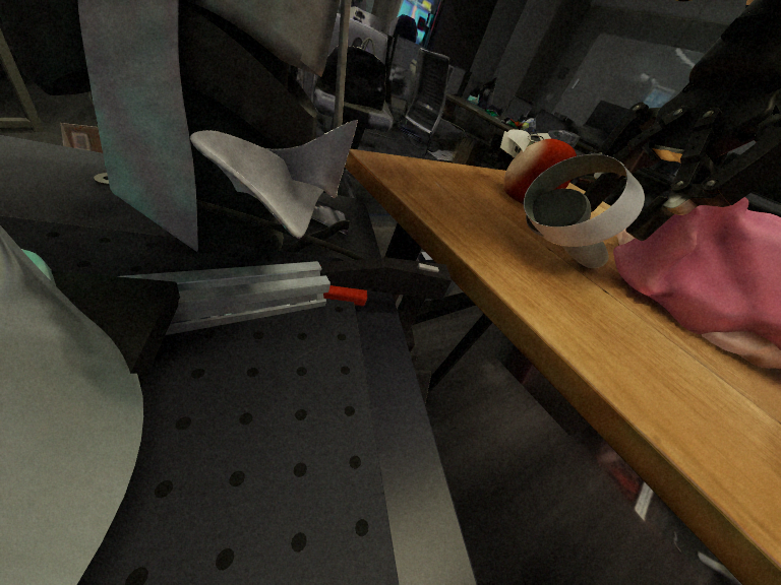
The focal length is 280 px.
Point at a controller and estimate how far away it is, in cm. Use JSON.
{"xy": [548, 207], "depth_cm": 26.6}
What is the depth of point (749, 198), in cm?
120.0
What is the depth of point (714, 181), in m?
0.207
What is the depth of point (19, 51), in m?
0.137
